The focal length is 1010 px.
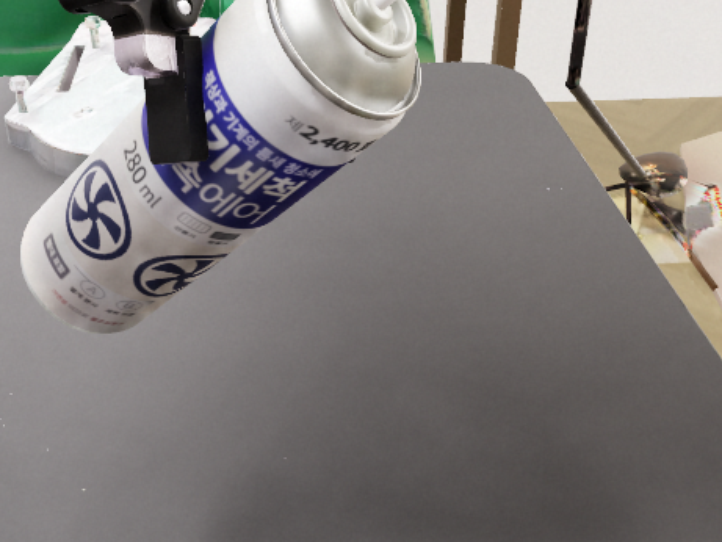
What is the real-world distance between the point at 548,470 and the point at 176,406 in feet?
0.624

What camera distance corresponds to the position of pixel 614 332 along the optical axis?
1.904ft

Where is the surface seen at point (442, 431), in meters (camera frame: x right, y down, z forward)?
(0.041, 0.081, 0.507)

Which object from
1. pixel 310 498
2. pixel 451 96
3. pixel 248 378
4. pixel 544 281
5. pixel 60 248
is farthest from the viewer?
pixel 451 96

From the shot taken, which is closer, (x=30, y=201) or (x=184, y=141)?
(x=184, y=141)

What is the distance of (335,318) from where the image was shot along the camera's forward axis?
0.585m

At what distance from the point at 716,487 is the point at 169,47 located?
33.6cm

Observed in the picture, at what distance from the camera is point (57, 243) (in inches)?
14.24

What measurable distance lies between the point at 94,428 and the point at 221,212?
225 mm

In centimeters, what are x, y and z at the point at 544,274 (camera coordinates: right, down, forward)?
(11.4, 0.2, 62.9)

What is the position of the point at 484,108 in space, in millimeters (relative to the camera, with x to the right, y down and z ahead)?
(103, -135, 837)

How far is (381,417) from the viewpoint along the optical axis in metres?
0.515

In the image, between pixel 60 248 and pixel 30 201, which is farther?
pixel 30 201

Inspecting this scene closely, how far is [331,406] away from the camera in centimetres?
52.1

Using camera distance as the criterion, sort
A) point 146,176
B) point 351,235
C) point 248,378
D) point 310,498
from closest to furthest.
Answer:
point 146,176 < point 310,498 < point 248,378 < point 351,235

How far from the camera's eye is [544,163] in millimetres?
756

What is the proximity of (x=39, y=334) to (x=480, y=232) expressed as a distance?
0.288 m

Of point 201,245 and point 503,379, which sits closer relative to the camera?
point 201,245

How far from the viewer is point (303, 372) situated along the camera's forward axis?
54.4cm

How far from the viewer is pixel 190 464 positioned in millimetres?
483

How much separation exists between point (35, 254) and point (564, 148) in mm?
500

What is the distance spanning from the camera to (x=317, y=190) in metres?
0.714

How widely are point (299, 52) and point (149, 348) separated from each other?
0.316 metres
